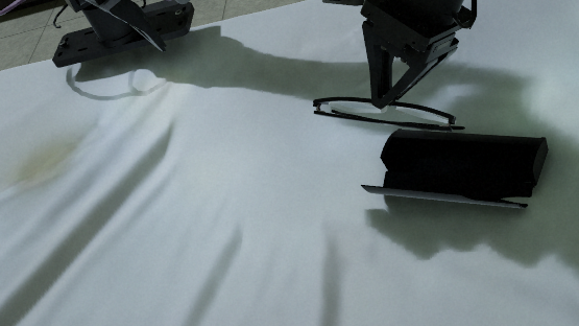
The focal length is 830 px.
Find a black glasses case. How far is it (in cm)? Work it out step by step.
Location: (501, 165)
Endpoints: (380, 157), (540, 173)
Size in pixels = √((540 - 380)² + (173 - 157)²) = 161 px
Physical size ≈ 16.6 cm
Depth = focal length · physical size / size in pixels = 830 · 16.6 / 161 = 85.6 cm
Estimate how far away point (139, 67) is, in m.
1.134
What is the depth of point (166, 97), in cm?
107.7
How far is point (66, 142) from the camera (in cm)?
105.3
